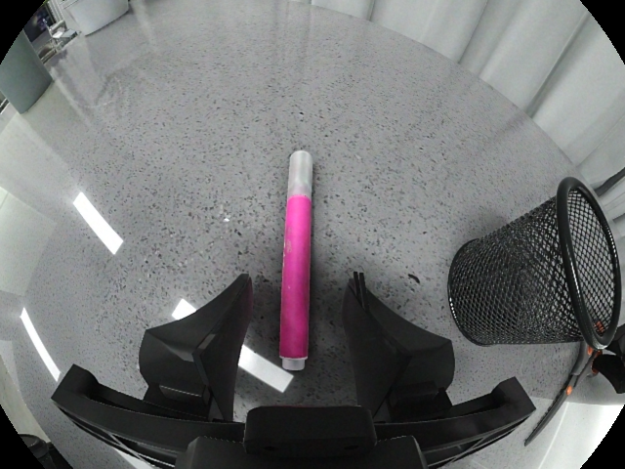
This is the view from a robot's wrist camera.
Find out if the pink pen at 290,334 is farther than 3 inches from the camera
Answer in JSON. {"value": true}
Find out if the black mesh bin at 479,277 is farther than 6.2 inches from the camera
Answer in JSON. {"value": false}
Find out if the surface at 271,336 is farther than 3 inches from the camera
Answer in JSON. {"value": true}
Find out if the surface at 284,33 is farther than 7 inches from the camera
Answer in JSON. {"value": true}
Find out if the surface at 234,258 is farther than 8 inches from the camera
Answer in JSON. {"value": false}
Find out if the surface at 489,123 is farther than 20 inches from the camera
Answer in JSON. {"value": false}
